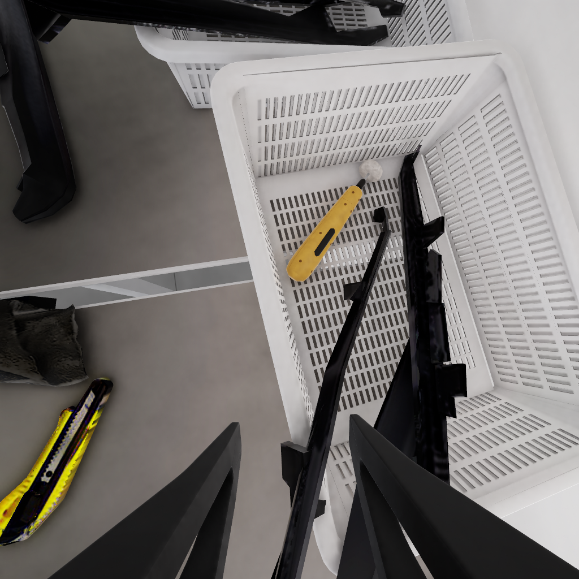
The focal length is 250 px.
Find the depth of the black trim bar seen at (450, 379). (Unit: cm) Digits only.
19.9
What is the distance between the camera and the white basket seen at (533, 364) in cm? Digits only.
27.5
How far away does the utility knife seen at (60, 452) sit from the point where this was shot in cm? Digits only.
23.9
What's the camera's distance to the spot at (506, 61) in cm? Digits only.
23.4
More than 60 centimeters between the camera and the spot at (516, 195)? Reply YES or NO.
NO
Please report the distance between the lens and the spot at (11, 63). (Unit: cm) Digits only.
26.6
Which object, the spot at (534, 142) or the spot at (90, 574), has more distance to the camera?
spot at (534, 142)
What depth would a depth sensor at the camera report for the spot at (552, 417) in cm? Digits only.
25.4
